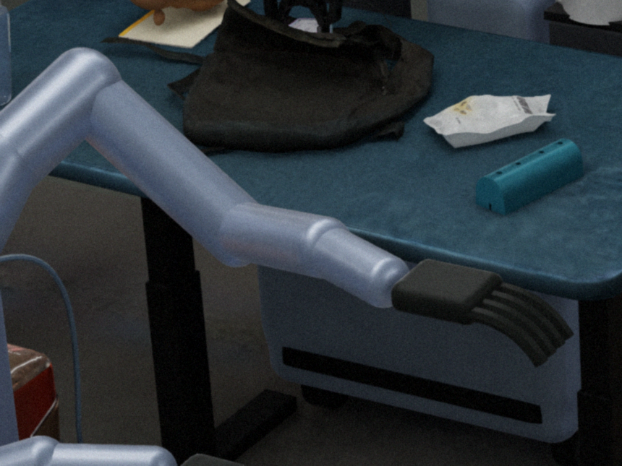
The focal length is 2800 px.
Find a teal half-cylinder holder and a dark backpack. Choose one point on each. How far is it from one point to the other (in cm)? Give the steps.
Teal half-cylinder holder: at (537, 165), depth ≈ 404.9 cm
Dark backpack: at (272, 61), depth ≈ 445.7 cm
Offset across the image ≈ 42.7 cm
Depth offset = 445.7 - 404.9 = 40.8 cm
Straight-line distance = √(offset across the image² + depth offset²) = √(42.7² + 40.8²) = 59.1 cm
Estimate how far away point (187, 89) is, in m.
4.489
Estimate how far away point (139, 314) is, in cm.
547.7
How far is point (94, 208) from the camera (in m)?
5.935
